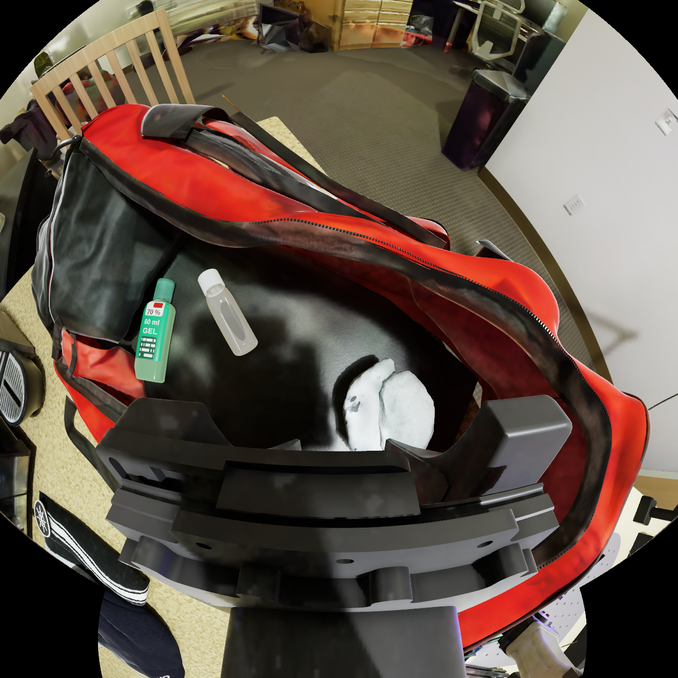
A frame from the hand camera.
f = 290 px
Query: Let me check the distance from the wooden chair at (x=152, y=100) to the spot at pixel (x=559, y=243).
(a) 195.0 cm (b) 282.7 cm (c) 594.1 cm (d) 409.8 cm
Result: a
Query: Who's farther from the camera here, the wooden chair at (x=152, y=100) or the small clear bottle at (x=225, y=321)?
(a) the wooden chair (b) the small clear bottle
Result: a
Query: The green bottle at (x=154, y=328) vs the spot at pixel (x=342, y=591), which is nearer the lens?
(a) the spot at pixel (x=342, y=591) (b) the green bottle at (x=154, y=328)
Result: a
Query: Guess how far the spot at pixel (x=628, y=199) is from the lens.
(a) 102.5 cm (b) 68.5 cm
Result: b
